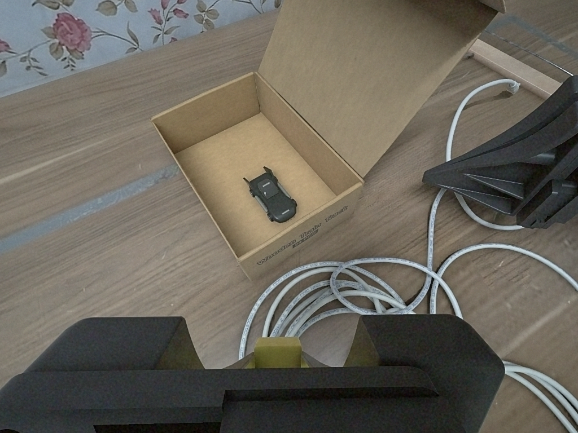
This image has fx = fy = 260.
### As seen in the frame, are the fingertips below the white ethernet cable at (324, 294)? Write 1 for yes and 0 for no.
1.

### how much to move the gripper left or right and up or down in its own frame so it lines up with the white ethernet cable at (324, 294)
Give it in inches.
1.7 inches to the right, then 1.4 inches down.

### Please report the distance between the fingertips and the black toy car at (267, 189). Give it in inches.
Approximately 7.4 inches.

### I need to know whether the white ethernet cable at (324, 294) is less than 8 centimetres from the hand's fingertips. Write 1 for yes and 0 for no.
0

